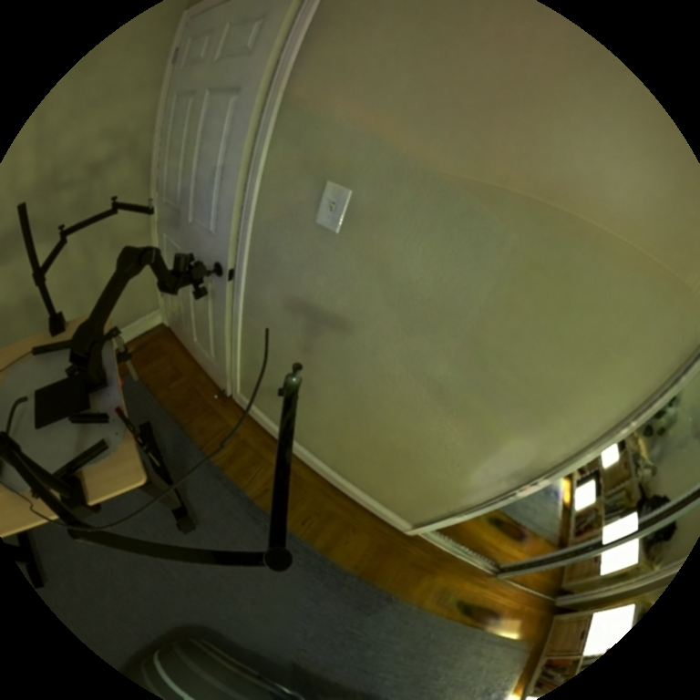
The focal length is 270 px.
Input: hey which is further back, the light switch plate near column 334, row 221 or pixel column 126, row 190
Output: pixel column 126, row 190
Input: Which has the lower depth value, pixel column 155, row 303 or pixel column 157, row 268?
Output: pixel column 157, row 268
Input: Judging by depth only, is pixel column 95, row 509 nearer to the viewer than pixel column 225, row 107?
Output: yes
Input: Depth comparison between pixel column 211, row 83 and pixel column 87, row 279: which is farther?
Output: pixel column 87, row 279
Input: How far is pixel column 126, row 190 located from the light switch plate near column 334, row 221? (in m)
Output: about 1.312 m
